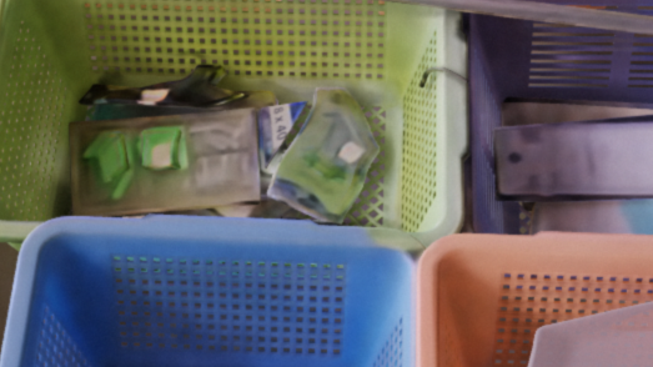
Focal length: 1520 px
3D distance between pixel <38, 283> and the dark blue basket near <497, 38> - 442 millimeters.
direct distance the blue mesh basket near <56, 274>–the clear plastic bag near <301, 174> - 238 millimeters.
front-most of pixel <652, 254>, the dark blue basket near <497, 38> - Pixel <652, 254>.
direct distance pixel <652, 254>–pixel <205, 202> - 364 millimeters.
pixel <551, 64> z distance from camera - 1270 millimeters.
